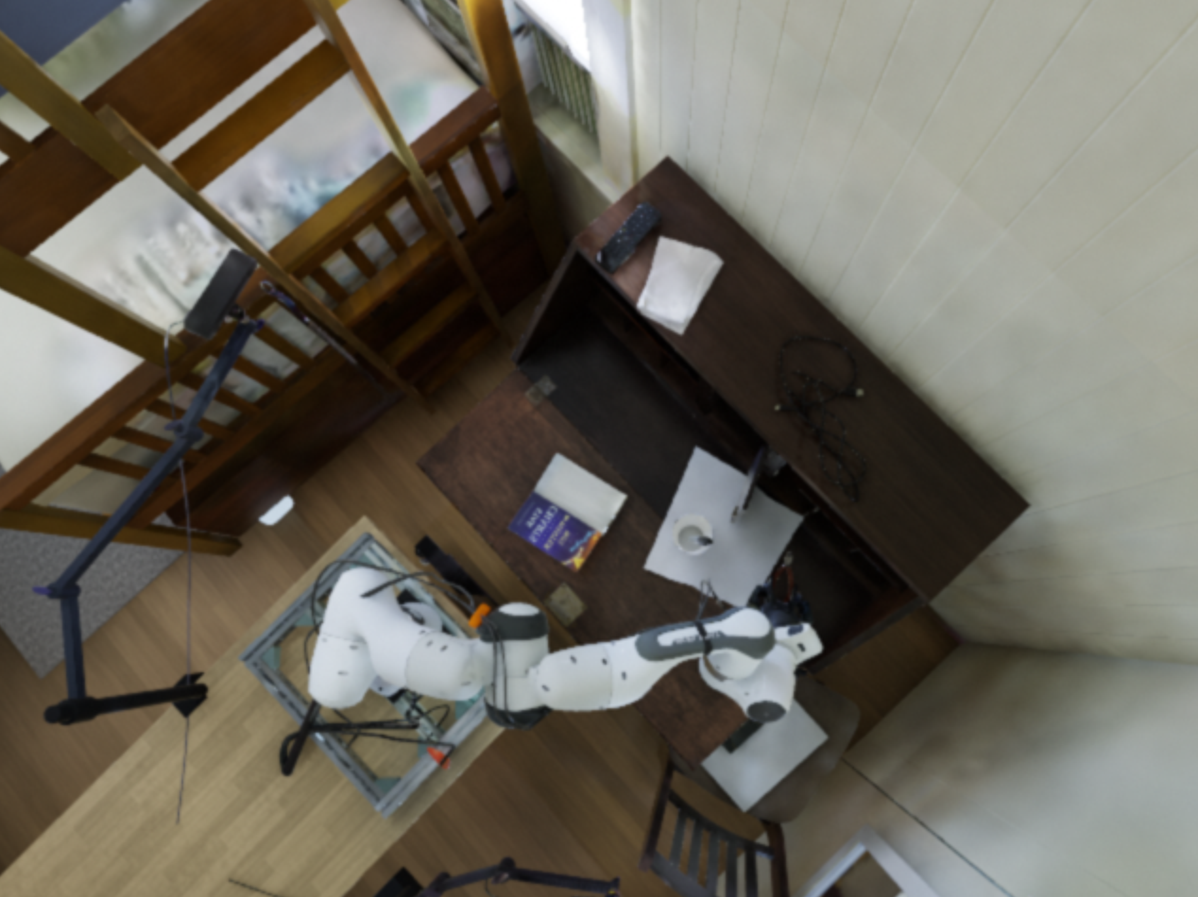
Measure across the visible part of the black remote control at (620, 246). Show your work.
Real size ~ 16.3 cm
Edge pixels: (601, 268), (655, 208)
Size in the image = sqrt((655 - 601)**2 + (268 - 208)**2) = 81 px
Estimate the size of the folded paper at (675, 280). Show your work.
Real size ~ 17.2 cm
Edge pixels: (656, 320), (693, 246)
Size in the image = sqrt((693 - 656)**2 + (320 - 246)**2) = 83 px
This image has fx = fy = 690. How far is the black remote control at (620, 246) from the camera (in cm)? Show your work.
Depth = focal length * real size / size in the image = 690 * 16.3 / 81 = 138.9 cm
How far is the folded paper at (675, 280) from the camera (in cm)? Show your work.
Depth = focal length * real size / size in the image = 690 * 17.2 / 83 = 143.0 cm
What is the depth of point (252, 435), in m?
1.980
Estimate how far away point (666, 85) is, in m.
1.282
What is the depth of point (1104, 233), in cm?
79.4
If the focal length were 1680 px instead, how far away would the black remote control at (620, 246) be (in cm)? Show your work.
Depth = focal length * real size / size in the image = 1680 * 16.3 / 81 = 338.1 cm
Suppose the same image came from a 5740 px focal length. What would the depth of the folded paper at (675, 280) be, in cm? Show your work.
Depth = focal length * real size / size in the image = 5740 * 17.2 / 83 = 1189.5 cm
